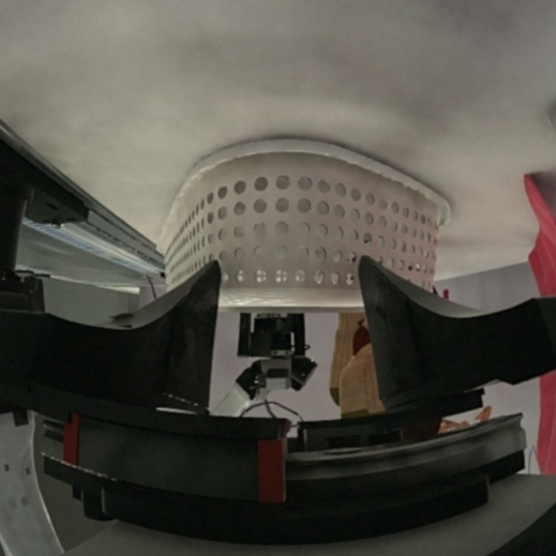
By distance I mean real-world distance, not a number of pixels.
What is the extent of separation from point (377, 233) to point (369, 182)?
3.2 centimetres

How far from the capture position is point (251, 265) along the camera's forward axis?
152mm

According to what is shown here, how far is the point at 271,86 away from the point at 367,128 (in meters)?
0.054

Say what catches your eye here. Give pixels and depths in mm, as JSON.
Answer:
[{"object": "white perforated basket", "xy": [193, 191], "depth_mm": 194}]

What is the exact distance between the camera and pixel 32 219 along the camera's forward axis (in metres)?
0.198

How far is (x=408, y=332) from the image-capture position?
85mm

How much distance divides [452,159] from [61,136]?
0.229 m

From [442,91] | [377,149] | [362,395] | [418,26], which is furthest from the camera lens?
[362,395]

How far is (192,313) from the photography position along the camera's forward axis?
0.348 ft

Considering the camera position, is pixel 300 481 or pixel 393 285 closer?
pixel 300 481

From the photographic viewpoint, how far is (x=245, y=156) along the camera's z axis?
0.149 meters

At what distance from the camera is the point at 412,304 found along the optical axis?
0.085 metres

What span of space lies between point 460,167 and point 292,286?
0.435 ft

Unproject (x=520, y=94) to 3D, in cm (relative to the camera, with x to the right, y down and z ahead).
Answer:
(10.5, -8.0, 7.3)

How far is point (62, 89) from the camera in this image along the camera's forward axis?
3.15 inches

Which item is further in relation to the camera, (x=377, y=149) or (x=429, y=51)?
(x=377, y=149)

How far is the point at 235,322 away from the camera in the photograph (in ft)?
3.413

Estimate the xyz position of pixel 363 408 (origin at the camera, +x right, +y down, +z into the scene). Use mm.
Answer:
(115, 180, 350)
